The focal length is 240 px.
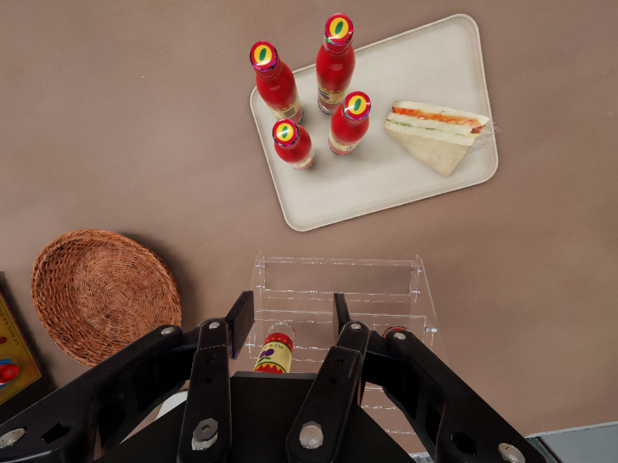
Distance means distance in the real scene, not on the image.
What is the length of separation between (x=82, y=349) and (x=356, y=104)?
672 millimetres

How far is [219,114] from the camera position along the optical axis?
1.404ft

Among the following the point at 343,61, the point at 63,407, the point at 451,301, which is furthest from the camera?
the point at 451,301

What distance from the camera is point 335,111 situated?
28.4 cm

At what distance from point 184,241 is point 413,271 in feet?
1.458

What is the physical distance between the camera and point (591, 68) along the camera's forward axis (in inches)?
15.04

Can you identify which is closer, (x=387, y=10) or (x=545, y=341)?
(x=387, y=10)

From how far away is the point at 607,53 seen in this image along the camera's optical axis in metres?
0.377

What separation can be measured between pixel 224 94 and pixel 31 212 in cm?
46.5

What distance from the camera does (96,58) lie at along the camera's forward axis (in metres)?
0.423

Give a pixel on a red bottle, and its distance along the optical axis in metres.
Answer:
(285, 334), 0.375 metres

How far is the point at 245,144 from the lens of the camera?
1.425 ft

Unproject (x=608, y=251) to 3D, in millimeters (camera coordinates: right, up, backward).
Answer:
(544, -36, -431)

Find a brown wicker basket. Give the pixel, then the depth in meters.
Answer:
(145, 324), 0.494 meters

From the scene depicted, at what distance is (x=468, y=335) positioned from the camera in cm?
47.6

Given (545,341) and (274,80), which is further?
(545,341)

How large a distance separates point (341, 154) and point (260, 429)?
1.324ft

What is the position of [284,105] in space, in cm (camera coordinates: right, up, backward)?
(-3.2, 16.5, -31.1)

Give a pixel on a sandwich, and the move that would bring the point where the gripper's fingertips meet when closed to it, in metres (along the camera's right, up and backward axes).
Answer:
[418,135], offset (0.174, 0.191, -0.195)

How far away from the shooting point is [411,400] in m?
0.098
